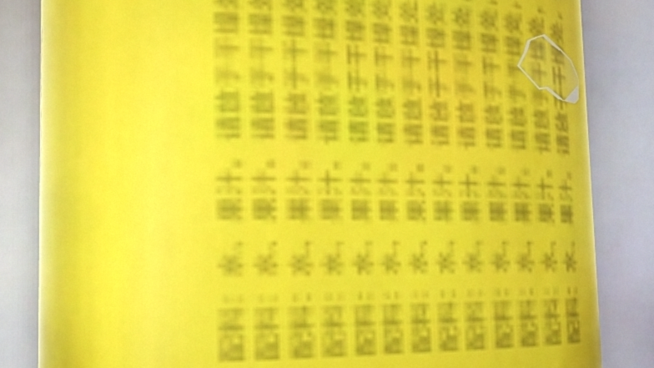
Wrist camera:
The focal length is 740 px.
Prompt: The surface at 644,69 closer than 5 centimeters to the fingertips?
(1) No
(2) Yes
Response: (1)

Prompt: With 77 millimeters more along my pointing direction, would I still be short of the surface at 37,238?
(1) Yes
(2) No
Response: (2)

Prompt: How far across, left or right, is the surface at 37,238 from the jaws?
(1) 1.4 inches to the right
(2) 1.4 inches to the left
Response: (2)

